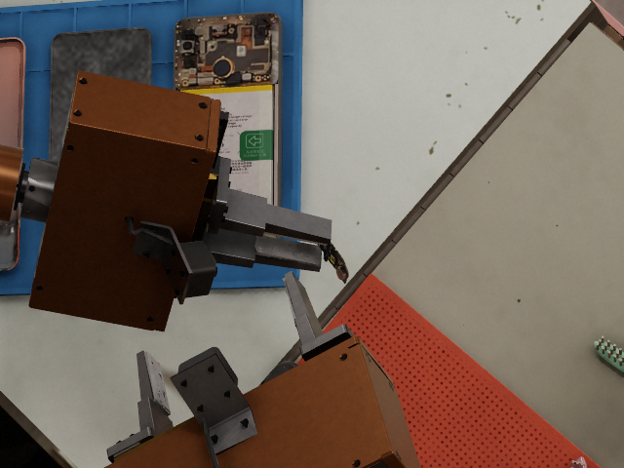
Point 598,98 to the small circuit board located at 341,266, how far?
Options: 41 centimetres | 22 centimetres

22 centimetres

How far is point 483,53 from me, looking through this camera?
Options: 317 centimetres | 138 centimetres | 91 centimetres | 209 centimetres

138 centimetres

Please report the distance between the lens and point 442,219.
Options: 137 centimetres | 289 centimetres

137 centimetres

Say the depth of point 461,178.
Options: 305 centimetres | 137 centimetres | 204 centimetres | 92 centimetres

137 centimetres

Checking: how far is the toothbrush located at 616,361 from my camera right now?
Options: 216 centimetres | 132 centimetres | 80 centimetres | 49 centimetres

132 centimetres

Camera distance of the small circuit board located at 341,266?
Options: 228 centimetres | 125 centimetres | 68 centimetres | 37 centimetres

125 centimetres

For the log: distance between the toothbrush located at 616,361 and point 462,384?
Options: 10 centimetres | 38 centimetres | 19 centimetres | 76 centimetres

10 centimetres

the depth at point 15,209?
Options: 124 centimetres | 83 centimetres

124 centimetres

